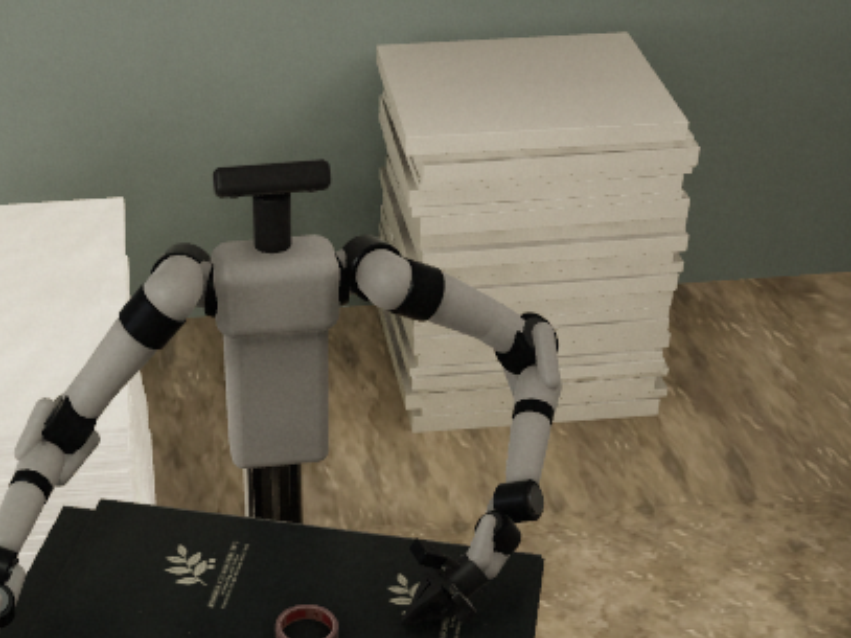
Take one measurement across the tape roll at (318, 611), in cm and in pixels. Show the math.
Physical span: about 9.4 cm
Opposite edges: (276, 631), (338, 631)
Span in the image = 338 - 276 = 62 px
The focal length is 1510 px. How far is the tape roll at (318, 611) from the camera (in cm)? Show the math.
Distance = focal length * physical span / span in the image = 1510 * 9.4 / 62 = 228.9 cm
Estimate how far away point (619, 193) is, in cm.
383.9
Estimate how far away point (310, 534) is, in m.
2.489
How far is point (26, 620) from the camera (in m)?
2.348
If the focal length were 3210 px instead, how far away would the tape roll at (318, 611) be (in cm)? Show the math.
Distance = focal length * physical span / span in the image = 3210 * 9.4 / 62 = 486.7 cm
